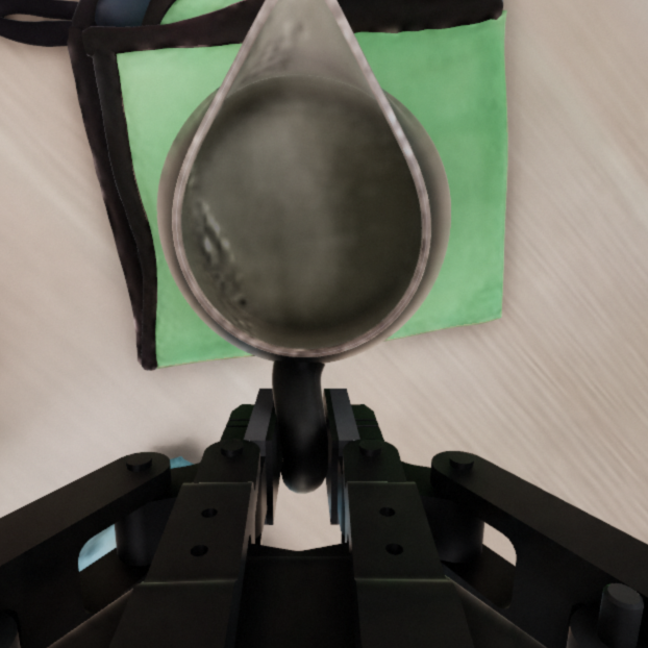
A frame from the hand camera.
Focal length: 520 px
Prompt: Camera-to-point <636, 365> range in cm? Number only.
Response: 25.2

Prompt: how far point <439, 439> from point <620, 587>
I need it in cm. Number only.
Response: 18.3

Prompt: quick q: the pitcher at <263, 239> under 10 centimetres from the cam?
Response: No.

Prompt: Of point <620, 587> and point <151, 468>, which lies nearer to the camera?
Response: point <620, 587>

Prompt: depth from camera for point <483, 548>
I need it in cm. Number only.
Response: 11.2

